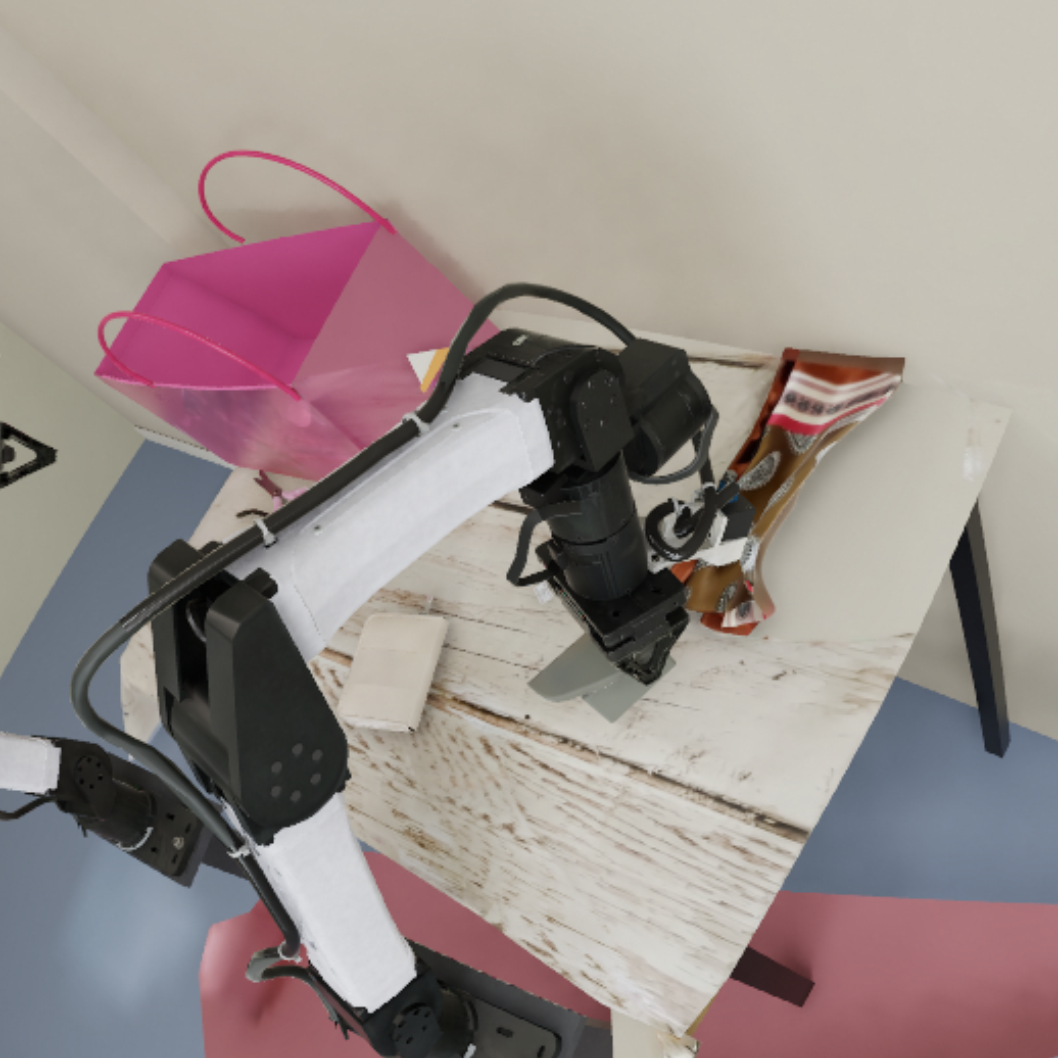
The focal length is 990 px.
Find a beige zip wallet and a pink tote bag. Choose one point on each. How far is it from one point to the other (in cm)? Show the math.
Beige zip wallet: pixel (387, 658), depth ≈ 93.3 cm
Pink tote bag: pixel (348, 323), depth ≈ 94.8 cm
Offset across the image ≈ 34.1 cm
Depth offset = 94.8 − 93.3 = 1.5 cm
Straight-line distance = √(offset across the image² + depth offset²) = √(34.1² + 1.5²) = 34.1 cm
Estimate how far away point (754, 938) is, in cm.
103.5
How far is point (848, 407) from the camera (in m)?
0.784
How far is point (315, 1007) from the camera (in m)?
1.303
